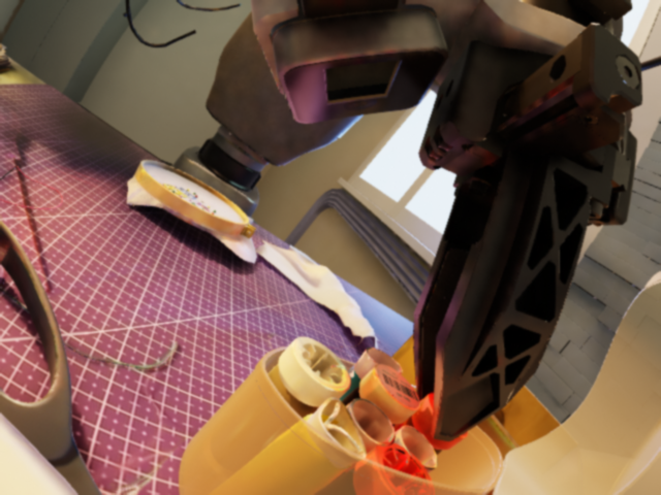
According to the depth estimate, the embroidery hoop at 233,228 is 231 mm from the camera.
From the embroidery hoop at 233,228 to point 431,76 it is 183 mm.
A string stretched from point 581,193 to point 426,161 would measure 49 mm.
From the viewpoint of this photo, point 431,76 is 79 mm away.
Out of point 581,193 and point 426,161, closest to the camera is point 581,193.
